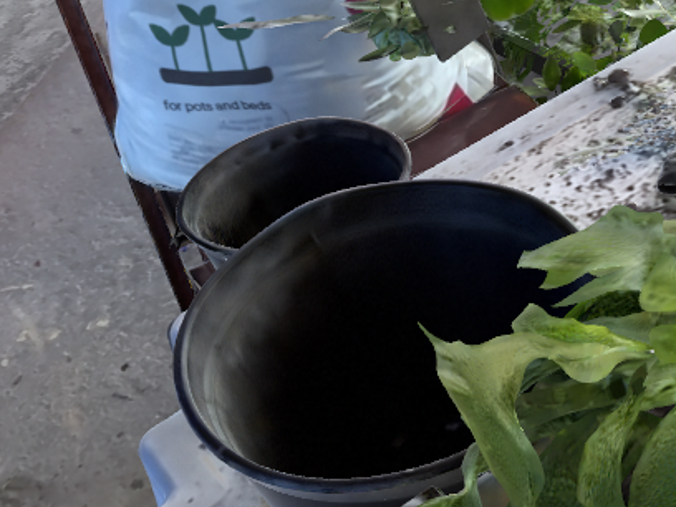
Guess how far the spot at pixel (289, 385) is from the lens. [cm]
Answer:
43.2 cm
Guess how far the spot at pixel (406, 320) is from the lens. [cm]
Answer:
45.0 cm
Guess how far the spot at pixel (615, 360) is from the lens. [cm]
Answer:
25.2 cm
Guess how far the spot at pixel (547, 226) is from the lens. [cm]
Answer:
39.2 cm
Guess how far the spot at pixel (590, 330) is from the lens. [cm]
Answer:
25.3 cm
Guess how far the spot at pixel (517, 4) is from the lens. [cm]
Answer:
133.9 cm
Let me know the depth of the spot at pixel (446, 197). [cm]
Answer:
42.1 cm
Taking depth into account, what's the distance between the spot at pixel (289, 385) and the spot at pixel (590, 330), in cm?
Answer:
19.7 cm
